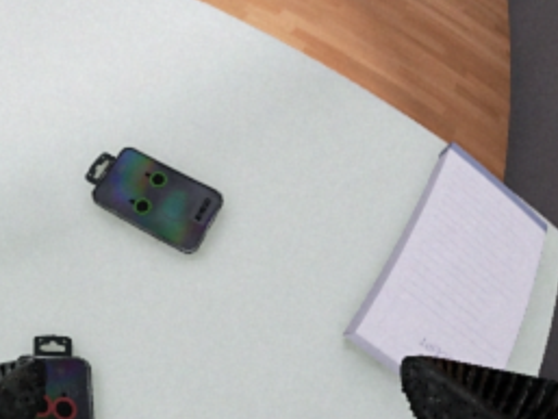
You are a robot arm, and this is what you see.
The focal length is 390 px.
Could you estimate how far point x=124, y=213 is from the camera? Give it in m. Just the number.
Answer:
0.27
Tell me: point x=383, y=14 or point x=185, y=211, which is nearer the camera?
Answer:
point x=185, y=211
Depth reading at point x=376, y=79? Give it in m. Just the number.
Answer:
1.49
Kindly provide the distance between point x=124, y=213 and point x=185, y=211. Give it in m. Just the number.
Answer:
0.05
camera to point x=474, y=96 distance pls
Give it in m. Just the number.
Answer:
1.62
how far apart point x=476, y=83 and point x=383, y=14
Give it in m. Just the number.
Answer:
0.56
